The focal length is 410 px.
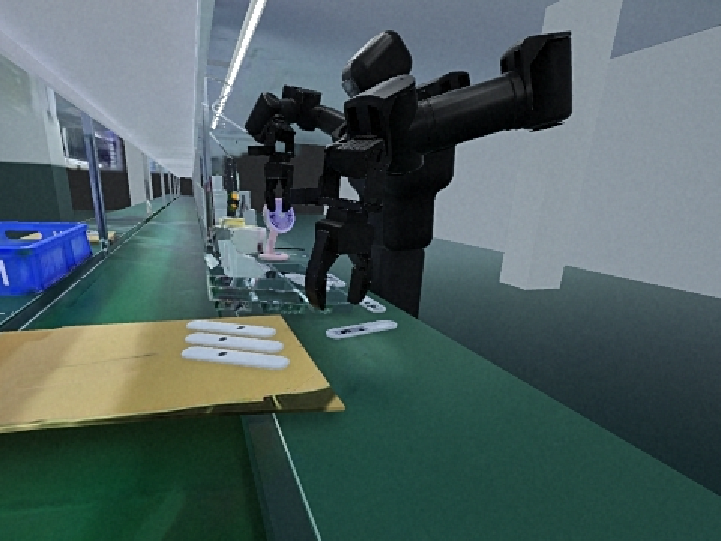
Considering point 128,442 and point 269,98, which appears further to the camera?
point 269,98

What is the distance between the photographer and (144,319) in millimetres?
823

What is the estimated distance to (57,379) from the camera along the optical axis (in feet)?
1.47

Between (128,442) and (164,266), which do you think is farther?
(164,266)

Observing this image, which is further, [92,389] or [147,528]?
[92,389]

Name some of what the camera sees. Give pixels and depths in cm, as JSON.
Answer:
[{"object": "tan cardboard sheet", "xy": [147, 380], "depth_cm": 46.3}, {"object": "white remote back cover", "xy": [238, 340], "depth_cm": 60.4}]

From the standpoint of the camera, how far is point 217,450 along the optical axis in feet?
1.33

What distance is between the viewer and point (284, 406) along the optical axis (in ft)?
1.40

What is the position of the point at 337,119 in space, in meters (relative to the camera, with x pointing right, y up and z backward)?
(-0.096, 0.486, -1.480)

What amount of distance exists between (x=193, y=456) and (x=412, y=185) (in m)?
0.87

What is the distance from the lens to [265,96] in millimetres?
1348

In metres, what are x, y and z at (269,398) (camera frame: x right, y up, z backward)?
(-0.106, -0.146, -0.442)

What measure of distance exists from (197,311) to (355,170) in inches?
19.84

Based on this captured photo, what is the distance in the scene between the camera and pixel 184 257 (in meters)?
1.60

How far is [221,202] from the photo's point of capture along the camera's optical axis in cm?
240.6

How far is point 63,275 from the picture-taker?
101.1cm

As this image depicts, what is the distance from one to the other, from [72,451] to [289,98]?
1379mm

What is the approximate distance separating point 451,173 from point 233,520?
0.99 meters
